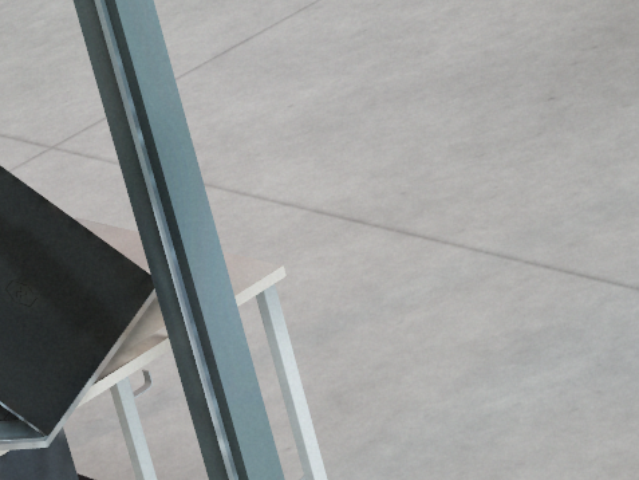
1. What depth does the camera see the spot at (122, 7) at in feet?
about 13.8 feet
2. Please tell me the depth of the spot at (154, 85) as seen from the camera. Use feet.
about 13.9 feet
3. Could you work out the distance between the spot at (113, 4) and the spot at (209, 221) in feet?
about 1.0 feet
4. What's the camera's distance to the spot at (209, 221) in feet?
about 14.2 feet
5. Can you tell if the spot at (142, 115) is more than 10 feet away from the camera? True or false?
true
6. How far back from the lens is the spot at (156, 34) in feet?
about 13.9 feet
7. Please report the distance between the lens and the spot at (113, 4). Use feet.
about 13.8 feet
